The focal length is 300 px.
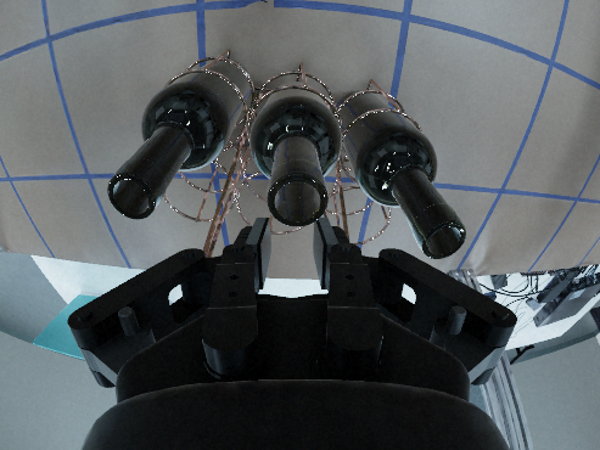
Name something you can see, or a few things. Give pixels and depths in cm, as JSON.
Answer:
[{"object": "black wine bottle", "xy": [304, 158], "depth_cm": 15.3}, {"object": "copper wire wine basket", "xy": [247, 124], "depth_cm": 25.8}]

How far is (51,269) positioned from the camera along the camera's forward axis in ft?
2.44

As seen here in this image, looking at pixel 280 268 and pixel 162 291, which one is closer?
pixel 162 291

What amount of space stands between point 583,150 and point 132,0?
760 millimetres

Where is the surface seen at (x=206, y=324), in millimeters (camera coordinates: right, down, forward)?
(-20, 22, 61)

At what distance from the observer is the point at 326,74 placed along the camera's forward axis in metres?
0.33

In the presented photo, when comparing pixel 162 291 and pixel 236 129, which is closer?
pixel 162 291

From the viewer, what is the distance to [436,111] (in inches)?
14.15

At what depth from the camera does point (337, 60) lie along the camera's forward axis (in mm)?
319

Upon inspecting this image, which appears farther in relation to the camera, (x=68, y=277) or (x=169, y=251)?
(x=68, y=277)

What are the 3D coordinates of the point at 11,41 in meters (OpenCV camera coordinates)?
(-0.443, -0.273, 0.245)

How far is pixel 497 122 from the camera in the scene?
36.2cm

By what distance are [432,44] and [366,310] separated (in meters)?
0.36

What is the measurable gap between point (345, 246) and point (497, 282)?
834 millimetres

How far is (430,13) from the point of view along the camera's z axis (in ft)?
0.89

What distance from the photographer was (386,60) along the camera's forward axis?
0.32 metres

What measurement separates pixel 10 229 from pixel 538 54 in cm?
112.0

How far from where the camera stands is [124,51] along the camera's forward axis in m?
0.30
